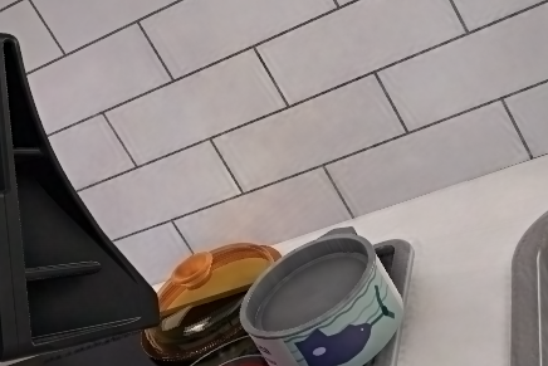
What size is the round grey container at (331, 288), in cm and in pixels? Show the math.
Physical size ≈ 6.3 cm
Edge pixels: (261, 351), (385, 269)
Size in the image = √((385 − 261)² + (351 − 269)²) = 149 px
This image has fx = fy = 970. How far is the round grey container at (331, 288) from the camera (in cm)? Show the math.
Depth = focal length × physical size / size in the image = 970 × 6.3 / 149 = 41.0 cm
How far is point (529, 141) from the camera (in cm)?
47.3
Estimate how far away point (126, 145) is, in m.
0.536
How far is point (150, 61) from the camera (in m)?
0.509
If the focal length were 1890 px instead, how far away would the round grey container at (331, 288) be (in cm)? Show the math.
Depth = focal length × physical size / size in the image = 1890 × 6.3 / 149 = 79.9 cm
